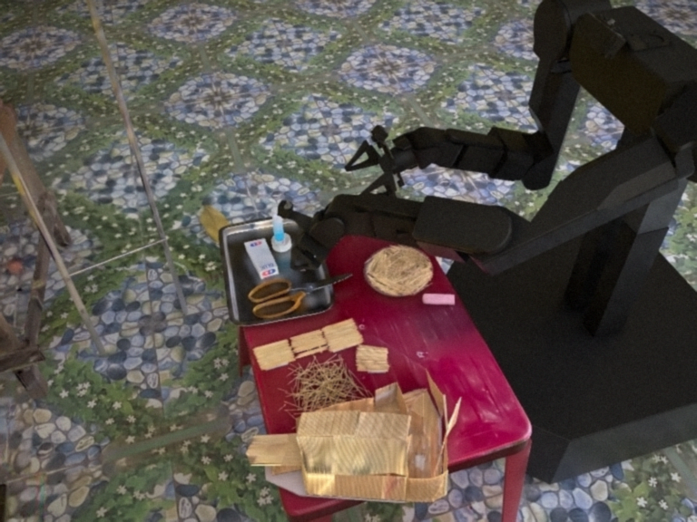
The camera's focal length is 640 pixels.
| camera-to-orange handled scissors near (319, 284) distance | 4.4 feet |
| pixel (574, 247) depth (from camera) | 5.9 feet |
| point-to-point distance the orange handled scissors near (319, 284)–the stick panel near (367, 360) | 0.7 feet |
